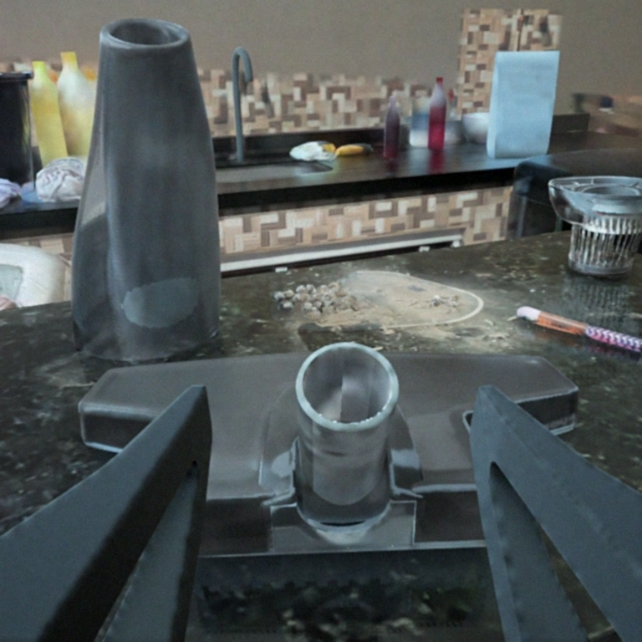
### the gray tapered cylinder how wide
75 mm.

### How much length does the gray tapered cylinder have?
188 mm.

### Which is farther from the spot the photo was taken from, the purple bottle at 393,129 or the vacuum filter?
The purple bottle.

### Which one is farther, camera-wise: the brush or the gray tapered cylinder?
The brush.

